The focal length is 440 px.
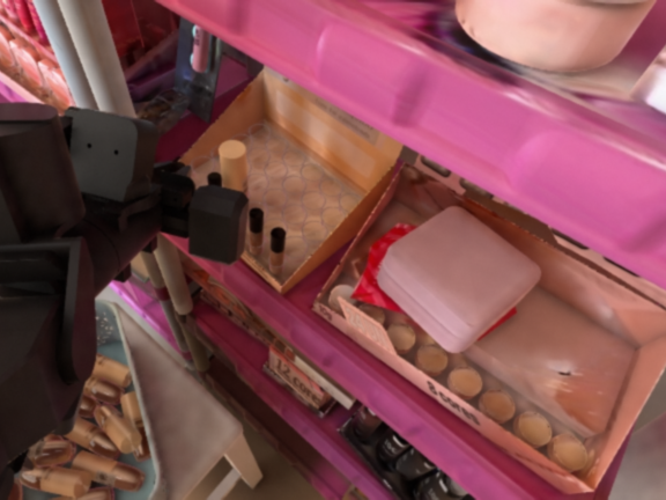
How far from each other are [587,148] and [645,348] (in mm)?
348

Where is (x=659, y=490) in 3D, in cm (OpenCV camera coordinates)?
(31.7, 23.4, 44.8)

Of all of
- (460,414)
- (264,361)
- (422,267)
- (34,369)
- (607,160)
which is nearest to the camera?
(607,160)

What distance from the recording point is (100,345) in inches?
24.66

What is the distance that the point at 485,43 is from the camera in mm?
177

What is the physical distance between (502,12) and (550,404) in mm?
348

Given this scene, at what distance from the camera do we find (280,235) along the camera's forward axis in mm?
415

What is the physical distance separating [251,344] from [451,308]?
0.457 m

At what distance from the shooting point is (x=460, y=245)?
0.389m

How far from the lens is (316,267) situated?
0.476 metres

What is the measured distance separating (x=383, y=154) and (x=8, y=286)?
352 mm

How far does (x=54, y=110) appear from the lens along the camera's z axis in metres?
0.227

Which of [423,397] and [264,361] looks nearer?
[423,397]

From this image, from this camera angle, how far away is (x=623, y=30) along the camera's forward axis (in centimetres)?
16.5

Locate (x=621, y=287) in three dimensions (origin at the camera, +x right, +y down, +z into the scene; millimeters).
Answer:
(250, 33, 398)

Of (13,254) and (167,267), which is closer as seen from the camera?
(13,254)

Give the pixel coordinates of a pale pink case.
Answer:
(428,280)

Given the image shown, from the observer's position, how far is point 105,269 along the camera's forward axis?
0.278m
